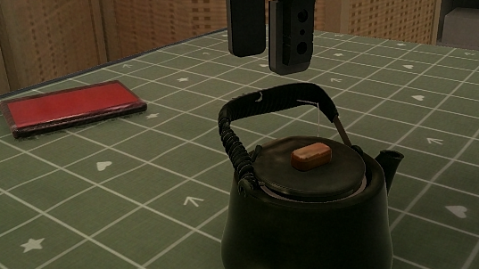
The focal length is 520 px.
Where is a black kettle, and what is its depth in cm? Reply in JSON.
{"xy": [359, 249], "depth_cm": 24.7}
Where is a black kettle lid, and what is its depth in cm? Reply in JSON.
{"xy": [334, 163], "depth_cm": 26.5}
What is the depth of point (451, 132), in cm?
45.9
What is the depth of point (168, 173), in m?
0.398
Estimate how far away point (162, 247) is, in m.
0.312
